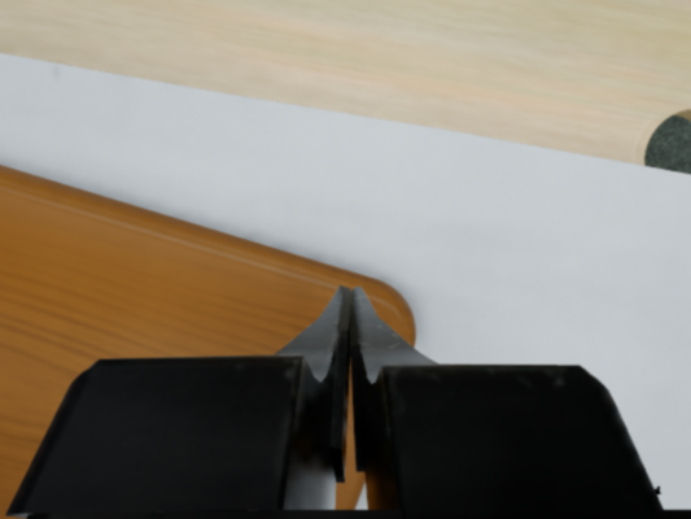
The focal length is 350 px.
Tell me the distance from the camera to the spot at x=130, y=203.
0.198 metres

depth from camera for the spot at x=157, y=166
0.194 metres

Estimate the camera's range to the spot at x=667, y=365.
0.211 metres

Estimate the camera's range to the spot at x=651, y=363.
0.211 metres

